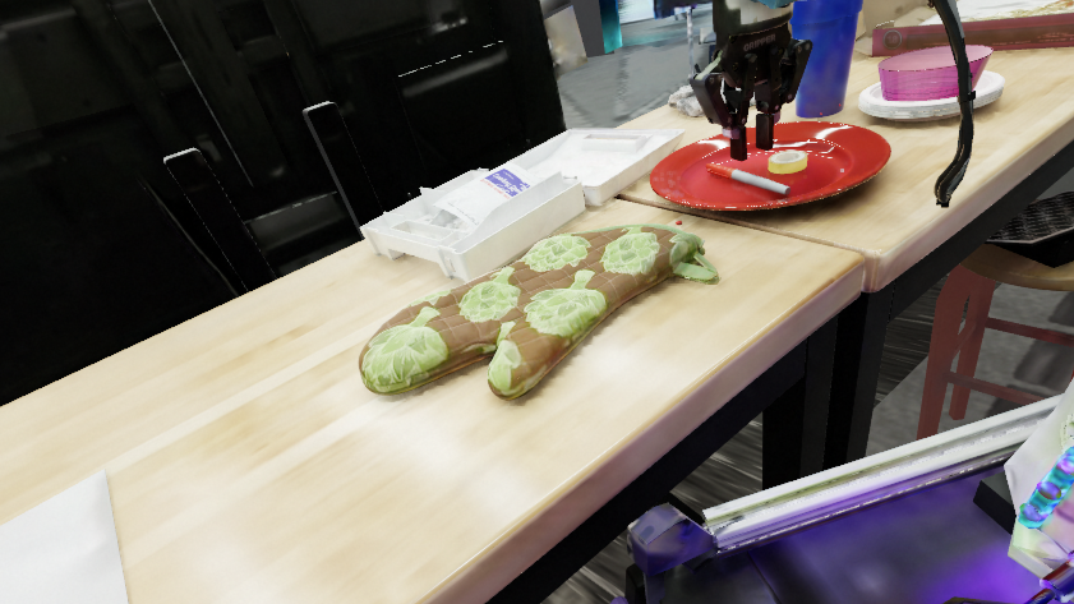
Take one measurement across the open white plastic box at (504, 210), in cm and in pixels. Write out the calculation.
True size ≈ 43.7 cm
Opposite edges: (388, 257), (680, 141)
Size in pixels = √((680 − 388)² + (257 − 141)²) = 314 px
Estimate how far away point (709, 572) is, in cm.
42.1
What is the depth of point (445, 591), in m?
0.308
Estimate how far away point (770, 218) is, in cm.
56.2
